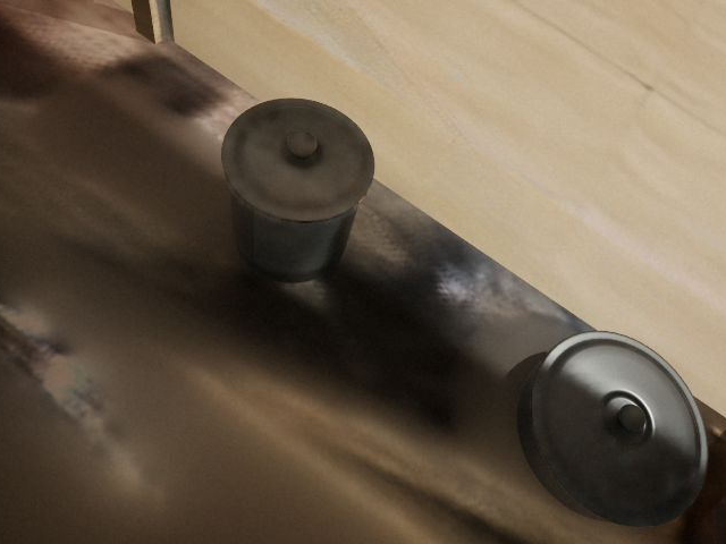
Tell me the distance from the viewpoint to the pot at [532, 448].
A. 128.6 centimeters
B. 59.1 centimeters
C. 279.9 centimeters
Answer:
B. 59.1 centimeters
Tell me the distance from the viewpoint to the spot at [323, 200].
A. 395.8 centimeters
B. 52.8 centimeters
C. 202.2 centimeters
D. 103.3 centimeters
Answer:
B. 52.8 centimeters
Tell me the distance from the viewpoint to the spot at [597, 376].
A. 60.4 centimeters
B. 119.2 centimeters
Answer:
A. 60.4 centimeters
Tell me the distance from the viewpoint to the spot at [690, 402].
A. 86.7 centimeters
B. 61.8 centimeters
Answer:
B. 61.8 centimeters
Tell me the distance from the viewpoint to the spot at [572, 349].
A. 32.9 centimeters
B. 62.0 centimeters
Answer:
B. 62.0 centimeters
Tell me the distance from the viewpoint to the spot at [636, 423].
A. 56.9 centimeters
B. 39.3 centimeters
Answer:
A. 56.9 centimeters
At what distance from the camera does the spot at [237, 137] appear?
A. 87.5 centimeters
B. 54.6 centimeters
Answer:
B. 54.6 centimeters
